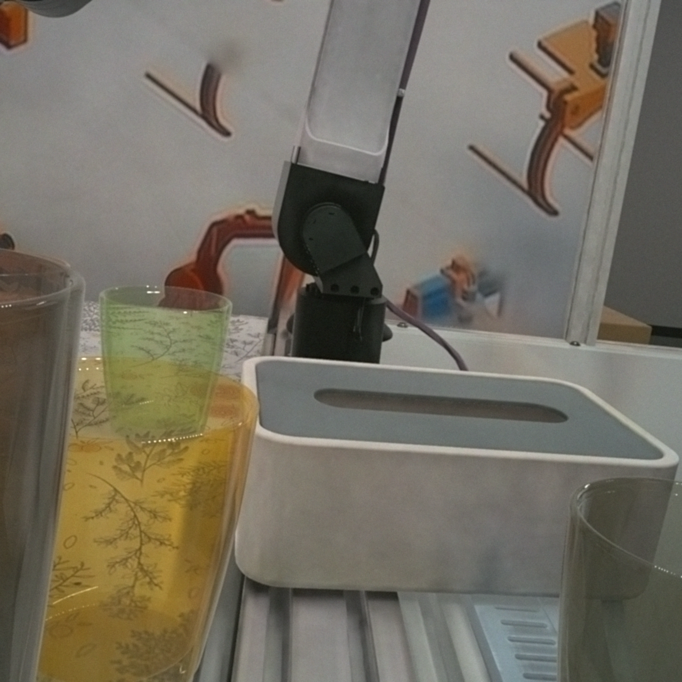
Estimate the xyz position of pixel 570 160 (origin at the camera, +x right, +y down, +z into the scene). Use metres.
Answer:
(0.243, -0.192, 0.868)

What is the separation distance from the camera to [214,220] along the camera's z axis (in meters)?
0.864

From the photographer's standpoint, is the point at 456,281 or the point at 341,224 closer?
the point at 341,224

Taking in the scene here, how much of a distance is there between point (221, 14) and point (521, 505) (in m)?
0.660

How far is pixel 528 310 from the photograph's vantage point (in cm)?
90.3

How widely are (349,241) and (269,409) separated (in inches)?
7.78

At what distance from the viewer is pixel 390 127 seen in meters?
0.552

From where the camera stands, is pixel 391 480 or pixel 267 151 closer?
pixel 391 480

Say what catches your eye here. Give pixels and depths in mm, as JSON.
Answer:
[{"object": "grey box", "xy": [346, 501], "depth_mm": 312}]

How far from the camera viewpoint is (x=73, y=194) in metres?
0.851

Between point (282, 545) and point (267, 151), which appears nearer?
point (282, 545)

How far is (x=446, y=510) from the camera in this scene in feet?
1.044

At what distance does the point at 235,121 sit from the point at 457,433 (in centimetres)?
59.1

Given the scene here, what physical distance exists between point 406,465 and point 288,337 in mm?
495

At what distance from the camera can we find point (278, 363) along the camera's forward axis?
413 mm

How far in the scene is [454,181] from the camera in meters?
0.867

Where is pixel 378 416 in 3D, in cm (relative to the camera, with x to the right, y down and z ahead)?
(1.6, 3.2, 34.7)

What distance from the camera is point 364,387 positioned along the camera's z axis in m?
0.388
